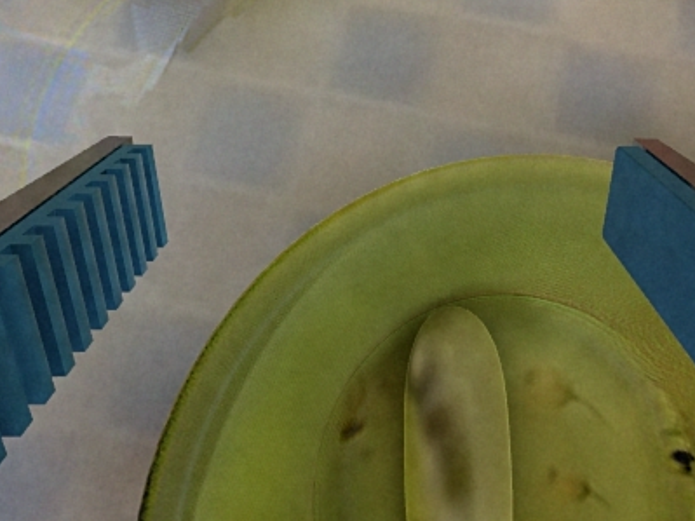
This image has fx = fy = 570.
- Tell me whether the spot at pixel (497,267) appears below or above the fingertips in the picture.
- The spot at pixel (497,267) appears below the fingertips in the picture.
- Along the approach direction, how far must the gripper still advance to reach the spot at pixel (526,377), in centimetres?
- 17.6 centimetres in the pointing direction.
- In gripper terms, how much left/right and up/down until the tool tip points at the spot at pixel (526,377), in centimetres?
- Just 7.8 centimetres to the right and 19.3 centimetres down.
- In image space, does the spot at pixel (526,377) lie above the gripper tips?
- No.
